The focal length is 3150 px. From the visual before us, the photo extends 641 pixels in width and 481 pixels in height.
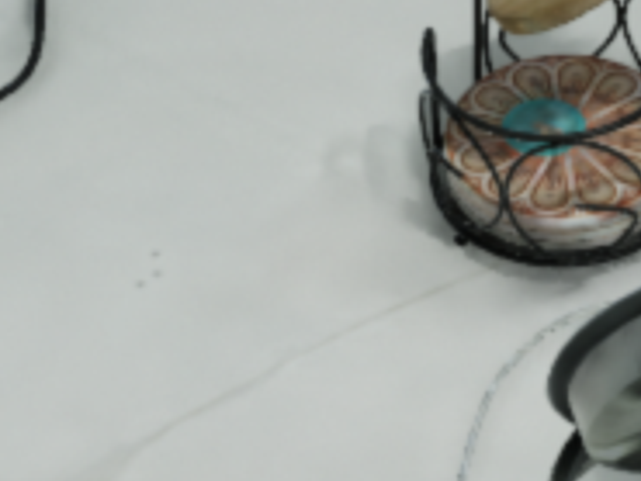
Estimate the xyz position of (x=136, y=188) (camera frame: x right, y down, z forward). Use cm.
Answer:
(-7.9, -2.2, 135.8)

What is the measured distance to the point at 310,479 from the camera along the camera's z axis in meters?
1.237

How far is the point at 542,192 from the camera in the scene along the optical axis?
129.3 cm

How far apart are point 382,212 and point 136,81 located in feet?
0.462

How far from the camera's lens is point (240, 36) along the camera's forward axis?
142.2 cm

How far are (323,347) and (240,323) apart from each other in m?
0.038

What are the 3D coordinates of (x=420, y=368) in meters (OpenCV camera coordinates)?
(0.041, 0.052, 1.273)

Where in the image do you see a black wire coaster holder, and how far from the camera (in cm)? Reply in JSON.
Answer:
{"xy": [431, 70], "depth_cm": 127.3}

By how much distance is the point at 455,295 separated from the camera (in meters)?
1.300

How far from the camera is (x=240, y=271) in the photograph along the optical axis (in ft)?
4.328

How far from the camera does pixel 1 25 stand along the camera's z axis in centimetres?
143.9

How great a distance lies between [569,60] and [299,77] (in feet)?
0.418

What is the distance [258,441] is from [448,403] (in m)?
0.077

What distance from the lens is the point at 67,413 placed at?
127.1 cm

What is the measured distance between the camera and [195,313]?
1.304 meters
